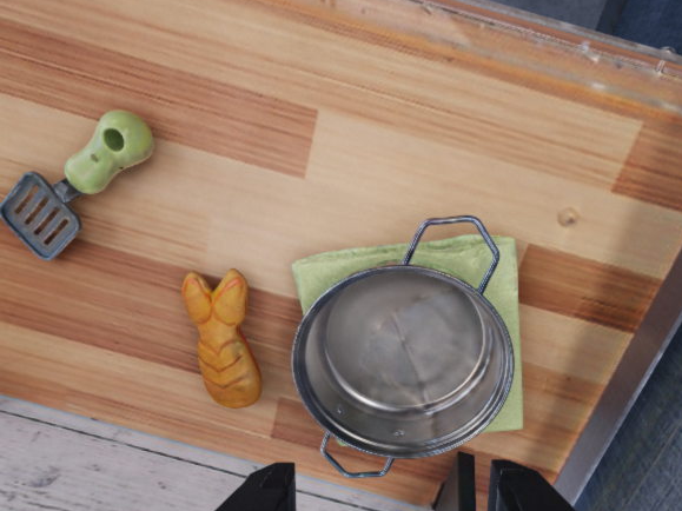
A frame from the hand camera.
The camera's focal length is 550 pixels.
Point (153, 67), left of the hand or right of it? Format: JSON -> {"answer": "left"}
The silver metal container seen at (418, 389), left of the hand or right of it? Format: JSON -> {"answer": "right"}
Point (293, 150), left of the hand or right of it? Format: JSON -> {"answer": "left"}
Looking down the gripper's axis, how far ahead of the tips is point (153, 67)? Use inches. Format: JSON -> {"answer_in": 5.6}
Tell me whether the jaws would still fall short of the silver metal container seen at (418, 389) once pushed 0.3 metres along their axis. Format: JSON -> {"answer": false}
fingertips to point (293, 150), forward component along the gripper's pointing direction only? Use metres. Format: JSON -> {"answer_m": 0.141}
